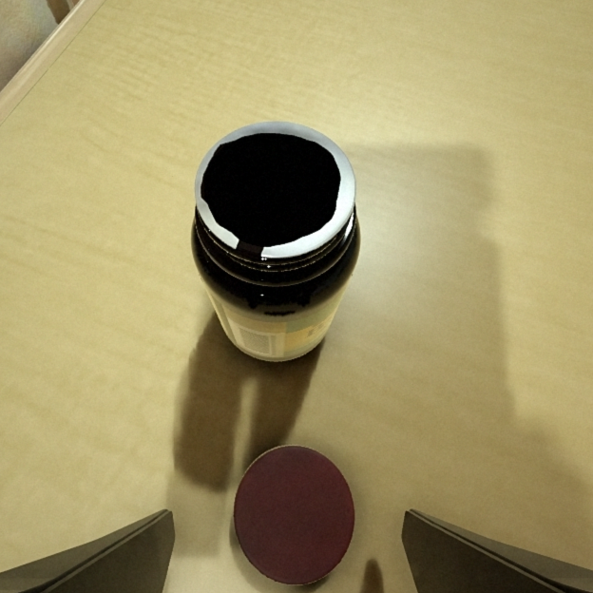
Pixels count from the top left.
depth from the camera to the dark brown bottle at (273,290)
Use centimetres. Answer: 9.9 centimetres.
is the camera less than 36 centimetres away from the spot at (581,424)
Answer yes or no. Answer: Yes.
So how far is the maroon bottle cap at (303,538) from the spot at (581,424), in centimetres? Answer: 11.3 centimetres.
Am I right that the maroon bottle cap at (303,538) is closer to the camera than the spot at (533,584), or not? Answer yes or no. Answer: No.
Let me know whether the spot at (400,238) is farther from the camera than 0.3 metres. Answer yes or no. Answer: No.
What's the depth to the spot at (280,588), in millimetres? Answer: 139 millimetres.
